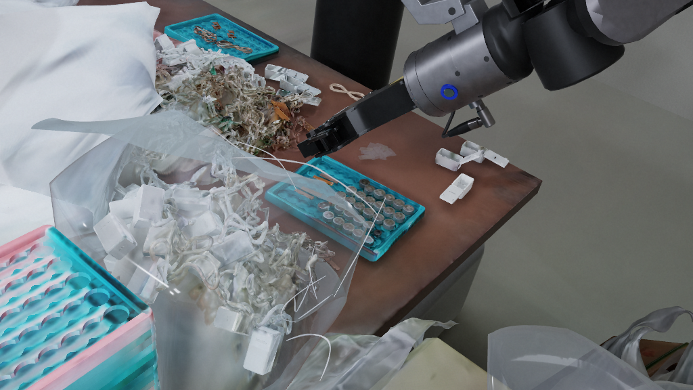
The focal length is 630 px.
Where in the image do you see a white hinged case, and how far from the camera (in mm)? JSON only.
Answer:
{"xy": [449, 194], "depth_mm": 636}

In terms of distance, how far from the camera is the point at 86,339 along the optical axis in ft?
0.99

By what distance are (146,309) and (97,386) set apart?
1.65 inches

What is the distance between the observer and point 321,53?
3.073 feet

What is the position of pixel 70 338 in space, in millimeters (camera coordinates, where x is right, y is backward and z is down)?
(-132, -301, 68)

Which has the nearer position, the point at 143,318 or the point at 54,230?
the point at 143,318

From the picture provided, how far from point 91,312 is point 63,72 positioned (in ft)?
0.66

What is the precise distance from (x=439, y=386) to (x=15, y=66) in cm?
35.1

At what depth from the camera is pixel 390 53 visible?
0.95m

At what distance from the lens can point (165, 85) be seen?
65.6 centimetres

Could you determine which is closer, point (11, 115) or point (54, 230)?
point (54, 230)

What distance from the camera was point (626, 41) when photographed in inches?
15.68

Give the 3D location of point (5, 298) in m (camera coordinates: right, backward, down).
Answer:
(-0.169, -0.314, 0.052)

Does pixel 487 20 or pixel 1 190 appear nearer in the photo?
pixel 1 190

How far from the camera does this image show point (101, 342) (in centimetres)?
29.6

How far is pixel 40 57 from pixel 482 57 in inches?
12.02

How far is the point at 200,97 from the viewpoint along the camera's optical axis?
2.068ft

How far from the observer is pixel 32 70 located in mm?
424
